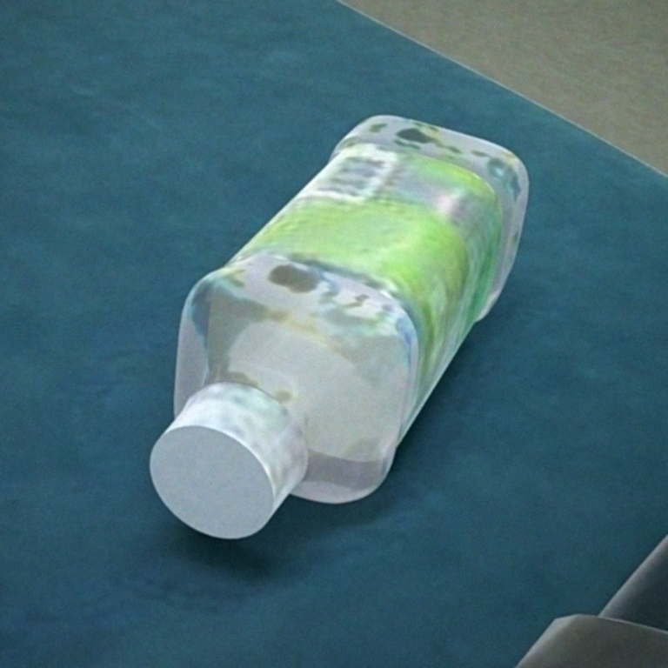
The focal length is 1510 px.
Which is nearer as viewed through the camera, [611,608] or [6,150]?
[611,608]

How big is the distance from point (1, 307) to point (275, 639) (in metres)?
0.151

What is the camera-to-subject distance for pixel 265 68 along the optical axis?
1.992 feet

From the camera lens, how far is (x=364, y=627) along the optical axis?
34.6 centimetres

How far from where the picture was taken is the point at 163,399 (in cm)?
41.0

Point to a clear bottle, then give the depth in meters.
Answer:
(344, 287), 0.368 meters

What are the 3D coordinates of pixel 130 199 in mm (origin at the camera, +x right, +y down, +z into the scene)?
(-68, -45, 502)

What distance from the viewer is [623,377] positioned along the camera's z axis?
1.468ft

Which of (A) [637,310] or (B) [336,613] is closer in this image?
(B) [336,613]

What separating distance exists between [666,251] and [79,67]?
236 millimetres

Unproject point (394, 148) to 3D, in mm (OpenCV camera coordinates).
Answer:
(17, -53, 434)

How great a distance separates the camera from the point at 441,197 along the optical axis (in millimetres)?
413

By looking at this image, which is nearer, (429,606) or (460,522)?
(429,606)

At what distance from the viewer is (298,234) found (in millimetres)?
385

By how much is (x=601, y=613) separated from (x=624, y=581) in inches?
0.68

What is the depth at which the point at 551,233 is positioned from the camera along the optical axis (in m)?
0.518

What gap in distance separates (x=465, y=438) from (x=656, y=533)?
5.7cm

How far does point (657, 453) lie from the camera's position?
41.7cm
